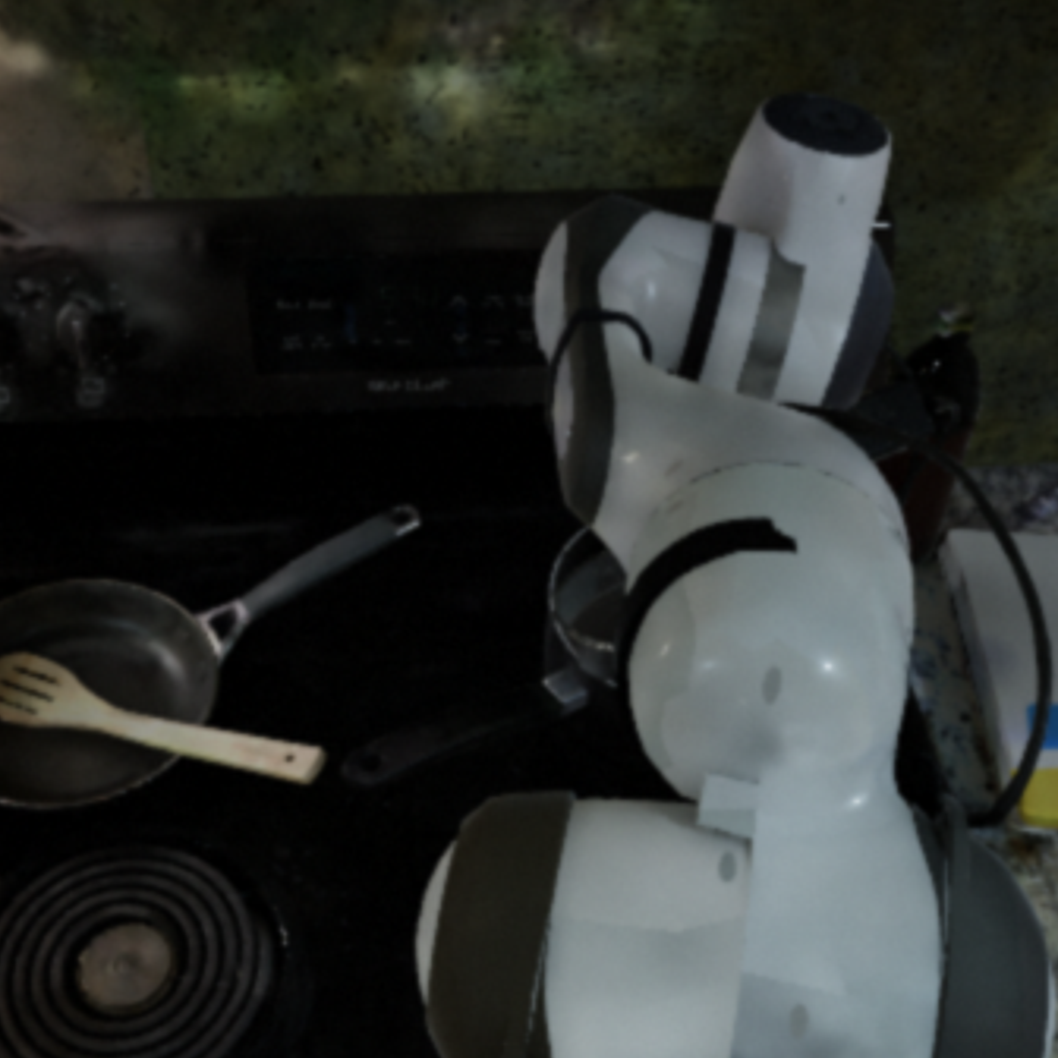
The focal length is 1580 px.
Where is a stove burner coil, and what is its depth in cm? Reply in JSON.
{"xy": [102, 974], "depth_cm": 103.7}
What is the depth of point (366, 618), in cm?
127.6
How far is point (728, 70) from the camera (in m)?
1.17
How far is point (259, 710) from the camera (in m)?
1.21
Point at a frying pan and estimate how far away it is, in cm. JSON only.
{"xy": [114, 625], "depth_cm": 123.2}
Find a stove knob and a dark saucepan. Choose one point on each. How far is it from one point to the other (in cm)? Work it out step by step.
Stove knob: at (102, 329), depth ≈ 114.4 cm
Dark saucepan: at (455, 735), depth ≈ 106.8 cm
Gap in the image plane ≈ 38.3 cm
Depth gap = 114.4 - 106.8 = 7.6 cm
Distance = sqrt(gap in the image plane^2 + depth gap^2) = sqrt(38.3^2 + 7.6^2) = 39.0 cm
